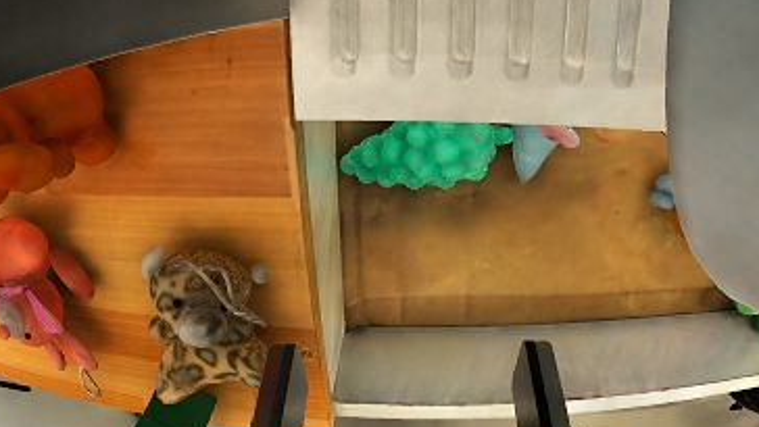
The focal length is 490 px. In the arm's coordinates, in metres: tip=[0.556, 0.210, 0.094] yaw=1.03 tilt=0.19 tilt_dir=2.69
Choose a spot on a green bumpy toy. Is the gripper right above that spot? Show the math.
Green bumpy toy: at (426, 159)
Spot straight below the gripper: (414, 169)
Offset right in the image ≈ 0.006 m
Offset up in the image ≈ 0.006 m
Image right, in the arm's axes = (cos(yaw), sin(yaw)) = (cos(1.03), sin(1.03)) = (0.515, 0.857)
Image up, in the arm's axes = (-sin(yaw), cos(yaw)) = (-0.857, 0.515)
Move = offset right × image right + offset up × image up = 0.006 × (0.515, 0.857) + 0.006 × (-0.857, 0.515) = (-0.002, 0.008) m
Goal = tip + move = (0.556, 0.210) + (-0.002, 0.008) = (0.554, 0.218) m
Length of the move = √((-0.002)² + 0.008²) = 0.008 m
Lined up (within 0.02 m)? 0.008 < 0.02, so yes
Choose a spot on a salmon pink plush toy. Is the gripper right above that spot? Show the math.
Salmon pink plush toy: at (34, 317)
Spot straight below the gripper: (414, 169)
Offset right in the image ≈ -0.160 m
Offset up in the image ≈ -0.029 m
Image right, in the arm's axes = (cos(yaw), sin(yaw)) = (cos(1.03), sin(1.03)) = (0.515, 0.857)
Image up, in the arm's axes = (-sin(yaw), cos(yaw)) = (-0.857, 0.515)
Move = offset right × image right + offset up × image up = -0.160 × (0.515, 0.857) + (-0.029) × (-0.857, 0.515) = (-0.058, -0.152) m
Goal = tip + move = (0.556, 0.210) + (-0.058, -0.152) = (0.498, 0.058) m
Length of the move = √((-0.058)² + (-0.152)²) = 0.163 m
Lined up (within 0.02 m)? 0.163 ≥ 0.02, so no
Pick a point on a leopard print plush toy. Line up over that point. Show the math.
Leopard print plush toy: at (211, 321)
Spot straight below the gripper: (414, 169)
Offset right in the image ≈ -0.067 m
Offset up in the image ≈ -0.016 m
Image right, in the arm's axes = (cos(yaw), sin(yaw)) = (cos(1.03), sin(1.03)) = (0.515, 0.857)
Image up, in the arm's axes = (-sin(yaw), cos(yaw)) = (-0.857, 0.515)
Move = offset right × image right + offset up × image up = -0.067 × (0.515, 0.857) + (-0.016) × (-0.857, 0.515) = (-0.021, -0.066) m
Goal = tip + move = (0.556, 0.210) + (-0.021, -0.066) = (0.535, 0.144) m
Length of the move = √((-0.021)² + (-0.066)²) = 0.069 m
Already lined up (within 0.02 m)? 0.069 ≥ 0.02, so no
